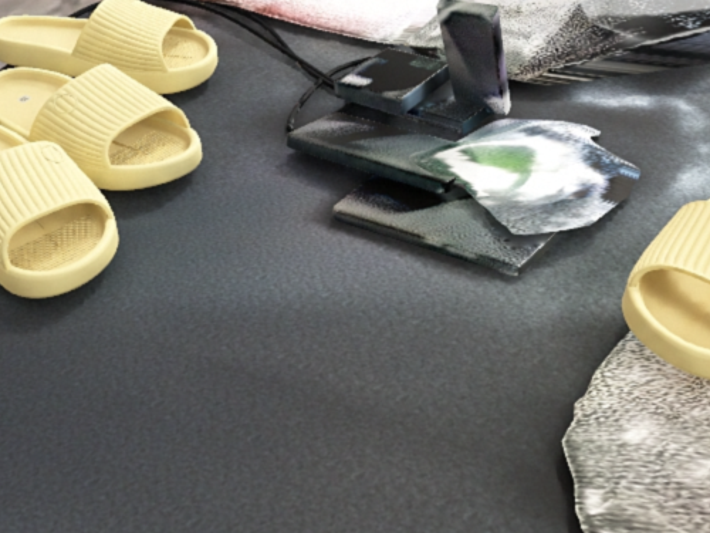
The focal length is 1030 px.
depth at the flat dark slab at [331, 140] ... 91.1 cm
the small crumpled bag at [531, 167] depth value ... 87.9 cm
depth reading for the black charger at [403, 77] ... 97.9 cm
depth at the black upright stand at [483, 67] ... 91.9 cm
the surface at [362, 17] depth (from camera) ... 113.2 cm
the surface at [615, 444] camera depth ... 65.0 cm
